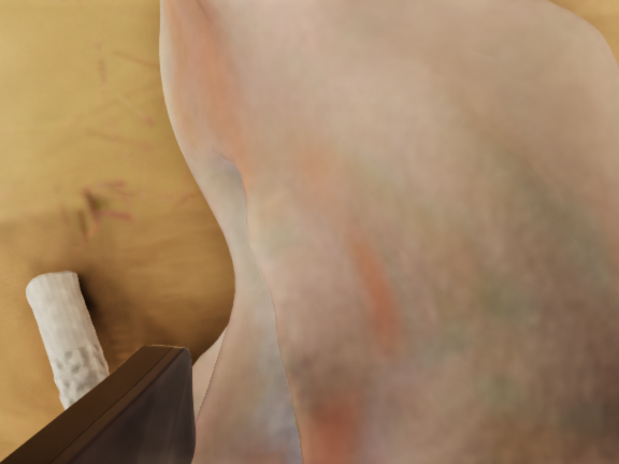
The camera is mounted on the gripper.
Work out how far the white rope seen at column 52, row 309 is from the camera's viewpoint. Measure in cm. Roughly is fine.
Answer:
14
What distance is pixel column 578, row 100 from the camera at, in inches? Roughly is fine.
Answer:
3
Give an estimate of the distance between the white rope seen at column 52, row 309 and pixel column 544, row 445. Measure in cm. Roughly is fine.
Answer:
13
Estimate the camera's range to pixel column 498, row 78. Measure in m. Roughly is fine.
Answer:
0.08
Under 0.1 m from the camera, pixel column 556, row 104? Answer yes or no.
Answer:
Yes.
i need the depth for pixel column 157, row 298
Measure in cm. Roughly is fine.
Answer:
15
